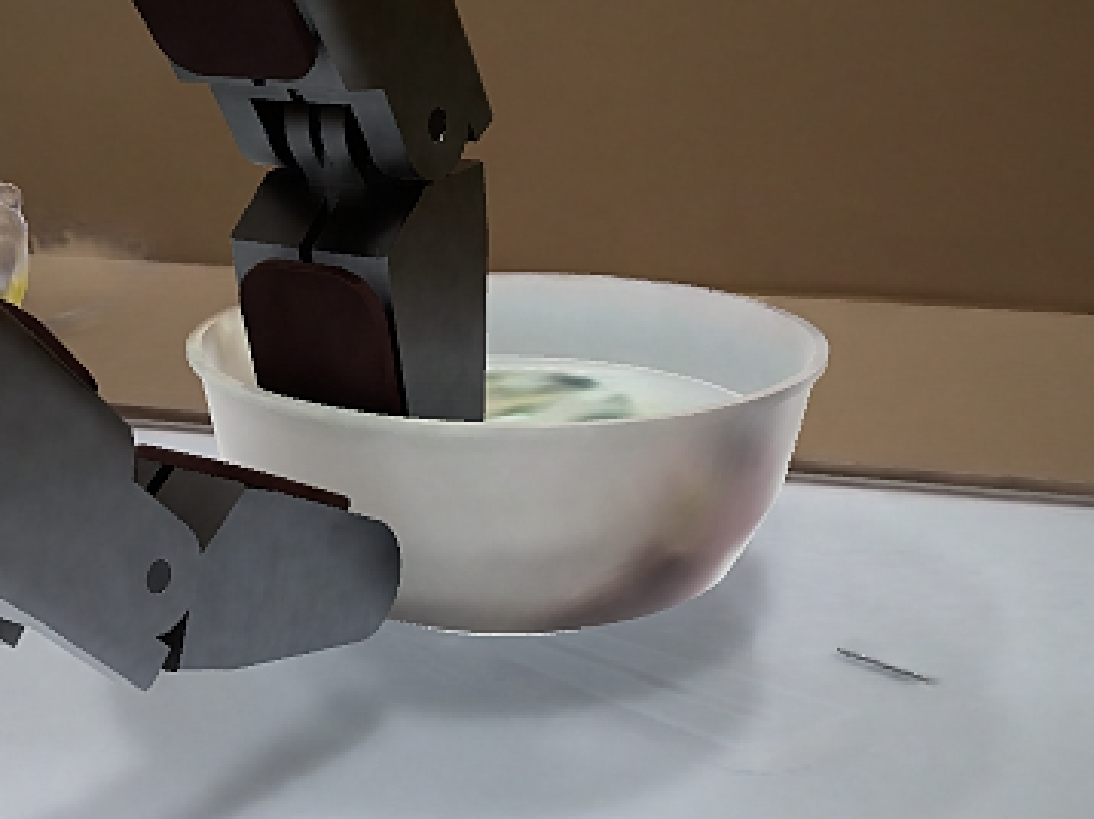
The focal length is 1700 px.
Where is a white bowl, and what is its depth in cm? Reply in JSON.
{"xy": [707, 472], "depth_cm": 29.0}
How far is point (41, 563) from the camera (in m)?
0.22
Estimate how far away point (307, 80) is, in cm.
25.2
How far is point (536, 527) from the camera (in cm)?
28.4
